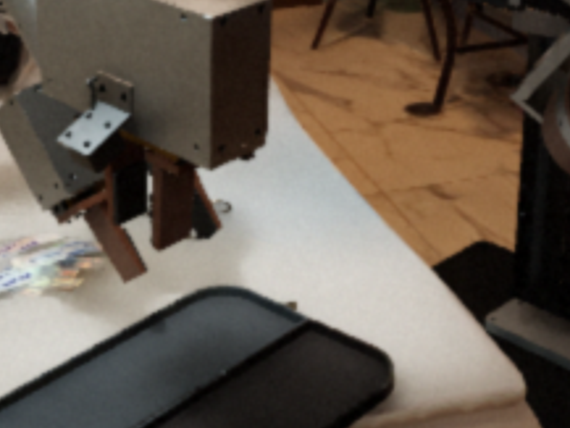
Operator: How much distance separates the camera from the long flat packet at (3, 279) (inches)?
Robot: 32.2 inches.
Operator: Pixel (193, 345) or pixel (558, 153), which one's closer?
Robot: Pixel (558, 153).
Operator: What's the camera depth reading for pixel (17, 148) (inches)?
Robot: 28.0 inches.
